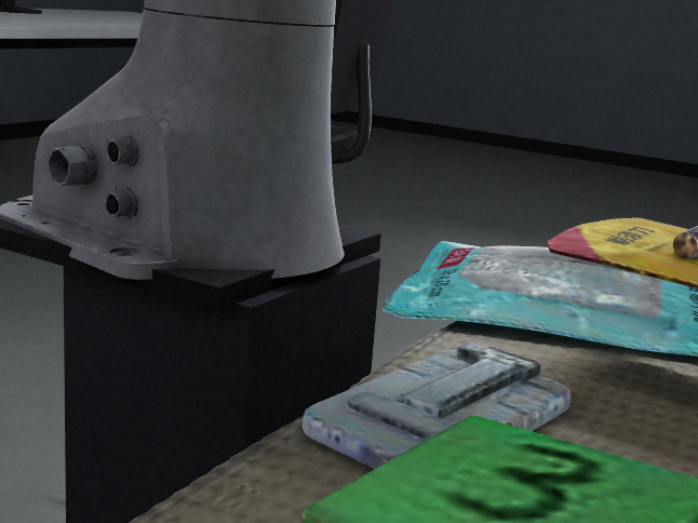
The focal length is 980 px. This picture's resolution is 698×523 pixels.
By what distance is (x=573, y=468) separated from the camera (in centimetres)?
22.1

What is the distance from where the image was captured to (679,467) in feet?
1.210

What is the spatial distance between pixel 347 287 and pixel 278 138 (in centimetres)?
11.3

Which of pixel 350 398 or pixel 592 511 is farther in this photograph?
pixel 350 398

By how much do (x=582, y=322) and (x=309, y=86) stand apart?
202mm

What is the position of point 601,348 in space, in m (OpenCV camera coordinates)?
(0.129, 0.045, 0.494)

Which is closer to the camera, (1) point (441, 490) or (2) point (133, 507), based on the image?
(1) point (441, 490)

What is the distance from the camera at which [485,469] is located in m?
0.217

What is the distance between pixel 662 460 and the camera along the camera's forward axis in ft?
1.225

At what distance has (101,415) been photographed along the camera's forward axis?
607mm

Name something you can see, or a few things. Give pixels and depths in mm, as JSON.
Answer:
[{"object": "yellow razor package", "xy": [642, 251], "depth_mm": 421}]

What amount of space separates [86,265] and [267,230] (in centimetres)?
10.5

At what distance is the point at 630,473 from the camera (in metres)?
0.220

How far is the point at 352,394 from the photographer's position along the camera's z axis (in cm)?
39.3

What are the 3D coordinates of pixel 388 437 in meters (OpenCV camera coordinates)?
(0.015, 0.065, 0.358)

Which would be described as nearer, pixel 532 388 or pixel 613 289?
pixel 532 388

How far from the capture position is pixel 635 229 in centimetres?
46.1

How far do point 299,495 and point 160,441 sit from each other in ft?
0.893
